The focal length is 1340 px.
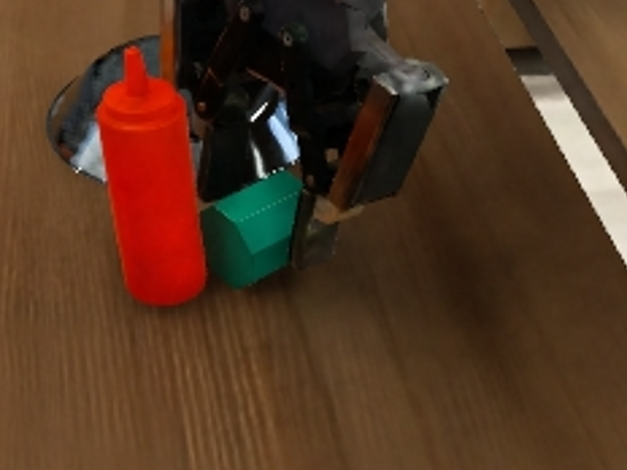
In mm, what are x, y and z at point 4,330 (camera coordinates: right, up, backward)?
(-125, -39, -564)

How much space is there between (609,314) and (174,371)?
186 mm

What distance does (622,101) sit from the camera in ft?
1.523

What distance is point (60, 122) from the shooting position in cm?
67.1

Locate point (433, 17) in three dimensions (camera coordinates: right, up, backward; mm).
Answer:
(70, 127, -777)

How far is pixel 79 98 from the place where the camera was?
2.185 ft

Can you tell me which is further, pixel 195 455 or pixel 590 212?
pixel 590 212

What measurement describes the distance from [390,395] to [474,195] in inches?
5.58

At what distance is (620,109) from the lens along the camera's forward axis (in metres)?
0.460

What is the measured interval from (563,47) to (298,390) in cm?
17.0

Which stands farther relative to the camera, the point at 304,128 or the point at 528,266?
the point at 528,266

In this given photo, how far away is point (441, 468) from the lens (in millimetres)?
504

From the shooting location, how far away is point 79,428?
52.1cm

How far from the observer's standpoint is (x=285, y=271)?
0.594m

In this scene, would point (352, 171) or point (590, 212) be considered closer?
point (352, 171)

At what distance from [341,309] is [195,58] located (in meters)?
0.124

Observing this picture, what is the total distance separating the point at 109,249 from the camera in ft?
1.986
